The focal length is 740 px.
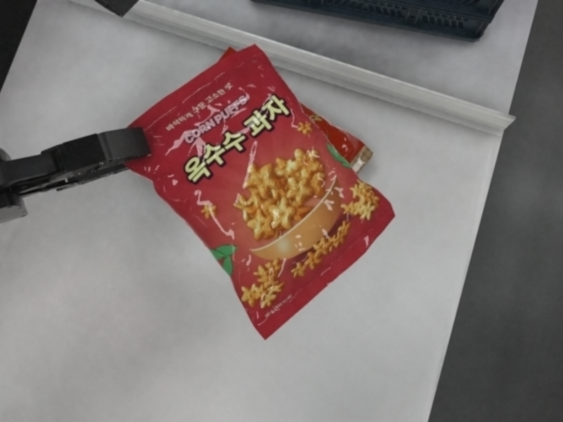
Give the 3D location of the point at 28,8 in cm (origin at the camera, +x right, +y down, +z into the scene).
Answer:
(-49.4, -39.6, 144.2)

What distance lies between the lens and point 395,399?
84.3 cm

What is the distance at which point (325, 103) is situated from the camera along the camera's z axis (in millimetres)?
908

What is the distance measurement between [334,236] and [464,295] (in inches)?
40.24

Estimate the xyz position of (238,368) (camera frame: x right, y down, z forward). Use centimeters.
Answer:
(-4.9, 18.1, 84.7)

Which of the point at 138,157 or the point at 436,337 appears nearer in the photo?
the point at 138,157

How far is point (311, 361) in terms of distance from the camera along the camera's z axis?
85.0 centimetres

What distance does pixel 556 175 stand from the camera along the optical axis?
1672 millimetres

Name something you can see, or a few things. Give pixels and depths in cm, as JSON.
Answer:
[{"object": "red snack bag", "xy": [265, 190], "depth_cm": 66.4}, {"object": "white divider strip", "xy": [222, 32], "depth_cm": 89.1}]

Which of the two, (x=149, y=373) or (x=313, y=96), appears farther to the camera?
(x=313, y=96)

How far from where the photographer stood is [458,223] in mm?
883

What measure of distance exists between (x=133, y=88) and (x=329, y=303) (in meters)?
0.353

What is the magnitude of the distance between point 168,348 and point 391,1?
1.565 feet

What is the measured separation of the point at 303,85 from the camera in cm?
91.2

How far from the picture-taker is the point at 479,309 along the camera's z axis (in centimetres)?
161.4

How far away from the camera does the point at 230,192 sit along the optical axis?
2.164ft

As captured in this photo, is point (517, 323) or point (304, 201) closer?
point (304, 201)

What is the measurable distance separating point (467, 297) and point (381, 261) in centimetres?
81.0
